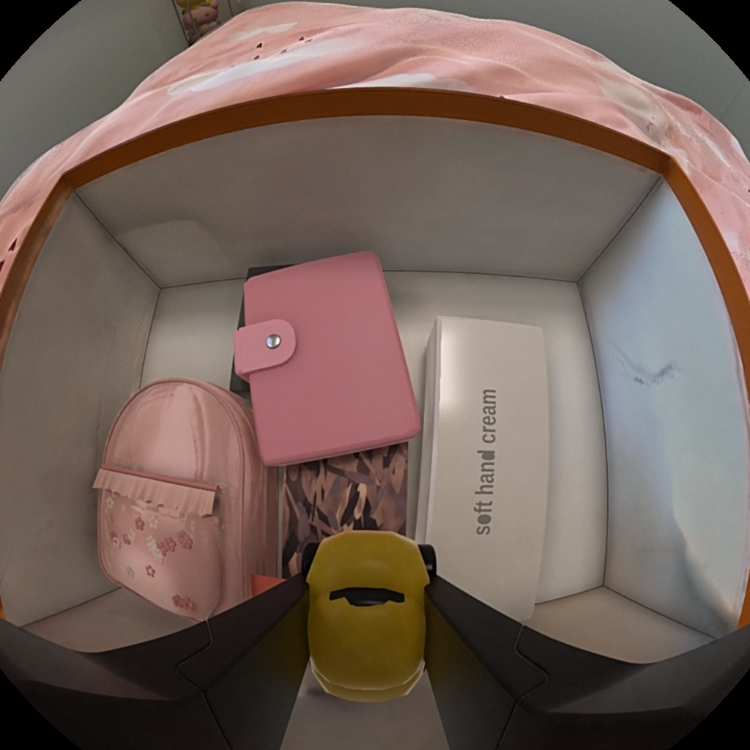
width of the pink card holder?
~7.2 centimeters
Camera-to-pink card holder range?
~13.2 centimeters
Looking at this photo, what's the depth of the white long carton?
~11.9 centimeters
